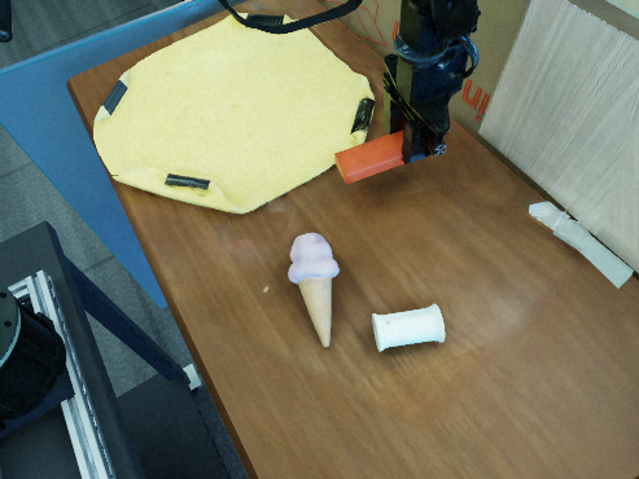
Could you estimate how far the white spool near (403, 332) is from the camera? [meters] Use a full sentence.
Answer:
The distance between the lens and the white spool near (403, 332) is 0.364 meters.
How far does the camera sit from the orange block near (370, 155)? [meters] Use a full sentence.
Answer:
The range from the camera to the orange block near (370, 155) is 0.441 meters.
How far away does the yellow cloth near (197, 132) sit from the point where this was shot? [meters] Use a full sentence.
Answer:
Along the camera's viewing axis, the yellow cloth near (197, 132) is 0.532 meters out.
